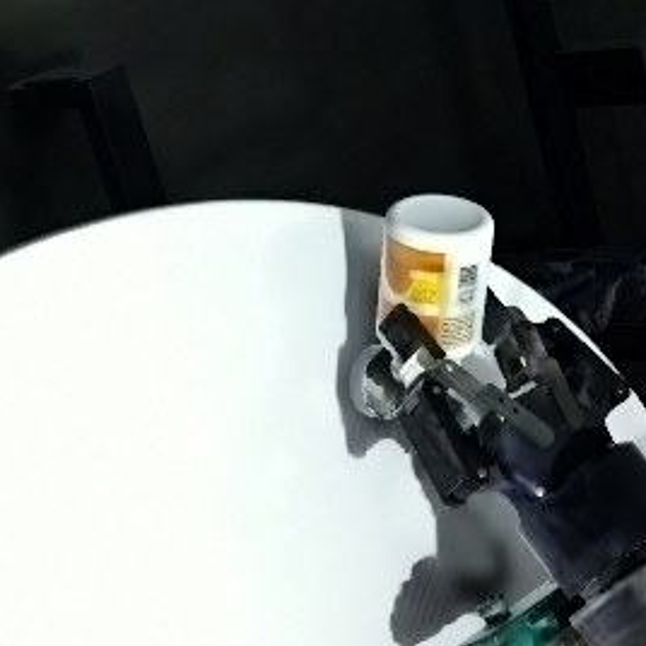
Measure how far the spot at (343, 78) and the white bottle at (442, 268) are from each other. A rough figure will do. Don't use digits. one hundred fifty-one centimetres
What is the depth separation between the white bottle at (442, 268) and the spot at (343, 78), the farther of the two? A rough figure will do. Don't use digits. one hundred forty-seven centimetres
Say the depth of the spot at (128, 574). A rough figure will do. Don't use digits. eighty-two centimetres
